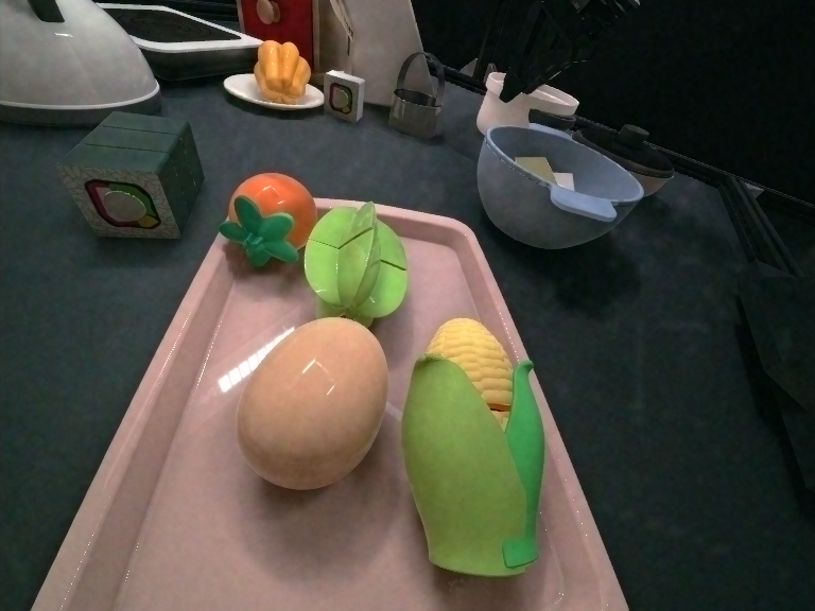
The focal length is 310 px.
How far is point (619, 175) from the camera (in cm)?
24.3
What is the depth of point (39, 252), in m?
0.14
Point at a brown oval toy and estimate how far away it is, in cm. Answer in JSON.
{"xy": [287, 433], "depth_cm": 7.5}
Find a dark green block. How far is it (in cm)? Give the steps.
Position in the image: (94, 184)
Edge pixels: (119, 237), (124, 148)
Size in the image = √((124 − 119)² + (237 − 148)²) = 89 px
Real size ≈ 4.3 cm
Distance from the camera = focal length × real size / size in the image = 310 × 4.3 / 89 = 15.0 cm
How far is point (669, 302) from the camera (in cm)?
22.4
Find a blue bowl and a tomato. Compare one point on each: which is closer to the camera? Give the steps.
Blue bowl: at (535, 220), depth ≈ 20.4 cm
Tomato: at (272, 198), depth ≈ 14.3 cm
Depths: 14.3 < 20.4
Closer: tomato
